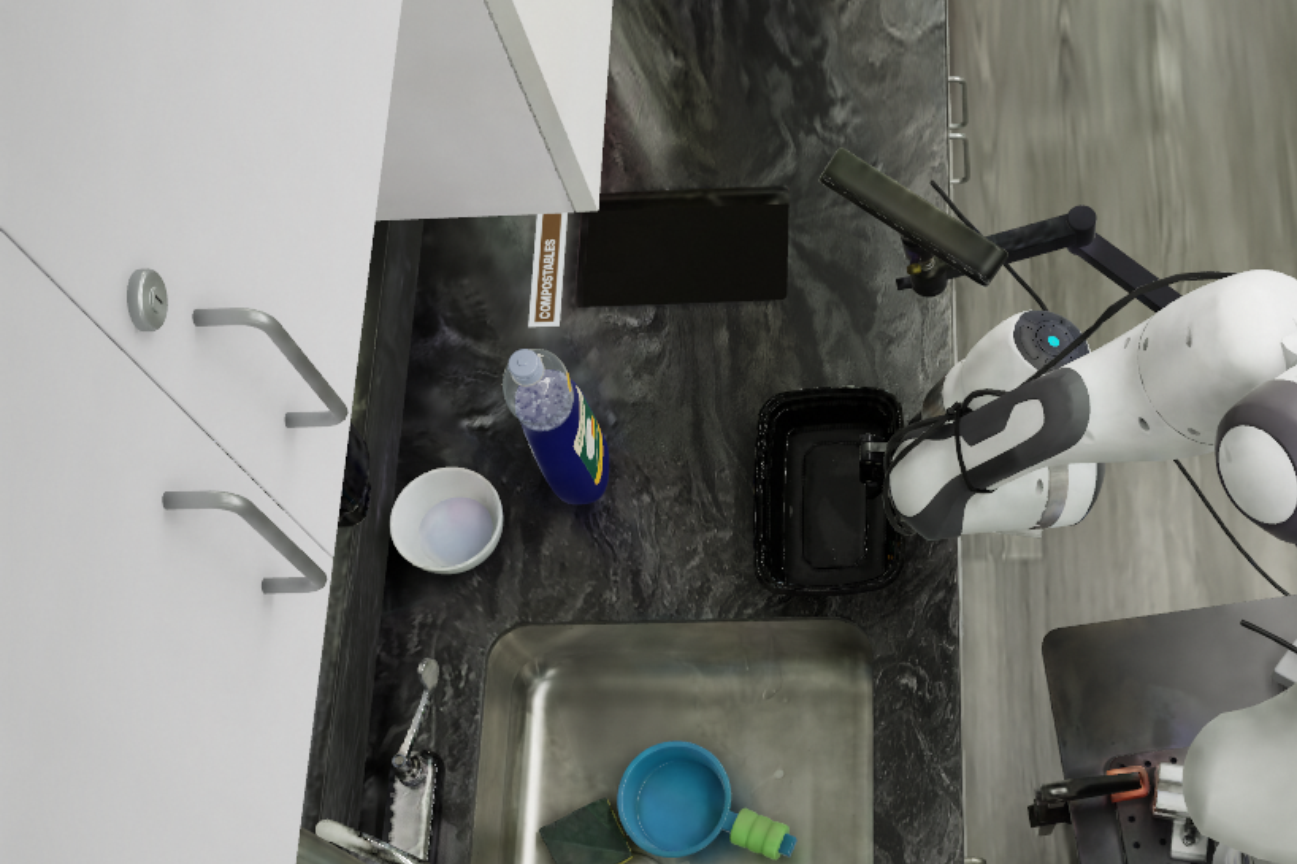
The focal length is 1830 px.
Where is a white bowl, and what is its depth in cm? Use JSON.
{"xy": [443, 501], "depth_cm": 192.5}
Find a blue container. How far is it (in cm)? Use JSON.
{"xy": [692, 812], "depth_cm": 192.7}
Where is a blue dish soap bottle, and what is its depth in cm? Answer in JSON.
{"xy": [554, 408], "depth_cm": 172.5}
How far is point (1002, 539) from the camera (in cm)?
278.6
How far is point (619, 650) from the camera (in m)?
1.97
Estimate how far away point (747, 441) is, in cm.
193.3
